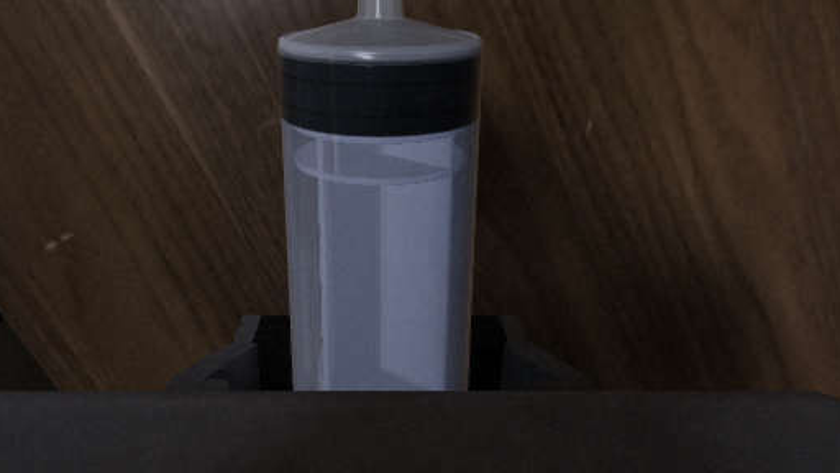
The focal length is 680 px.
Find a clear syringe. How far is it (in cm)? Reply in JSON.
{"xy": [374, 92], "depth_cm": 13.8}
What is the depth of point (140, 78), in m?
0.242
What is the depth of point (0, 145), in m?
0.251
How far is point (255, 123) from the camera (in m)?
0.248
